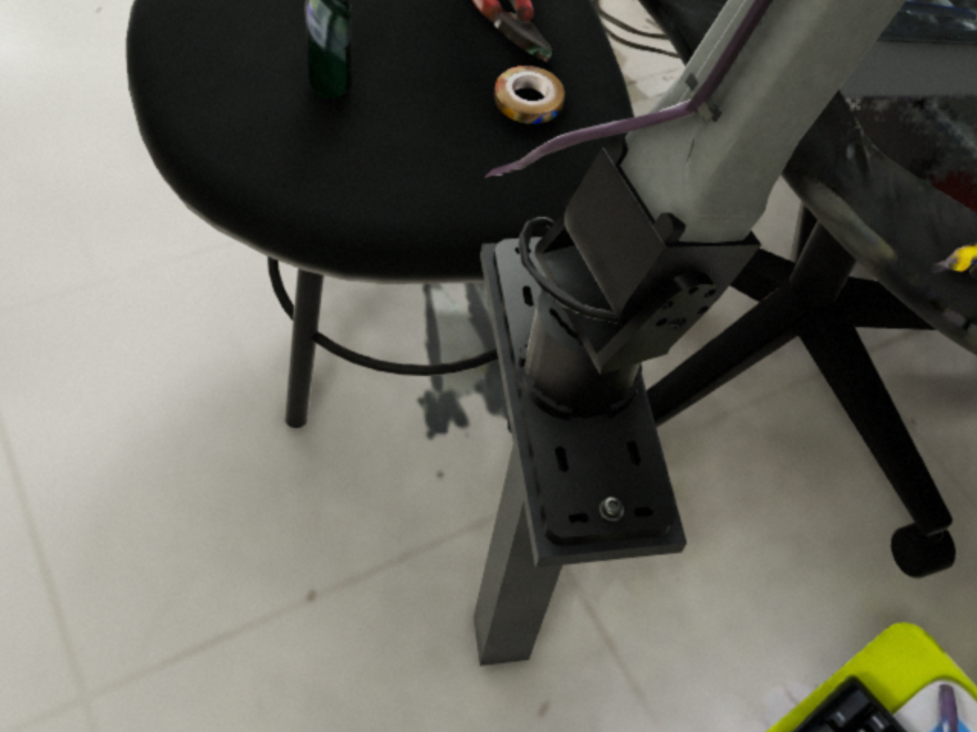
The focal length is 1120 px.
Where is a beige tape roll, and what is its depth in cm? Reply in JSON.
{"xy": [505, 87], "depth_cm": 80.6}
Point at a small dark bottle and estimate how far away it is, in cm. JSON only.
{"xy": [323, 17], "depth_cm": 74.3}
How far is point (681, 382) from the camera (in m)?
1.04
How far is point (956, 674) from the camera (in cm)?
82.8
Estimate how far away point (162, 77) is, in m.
0.78
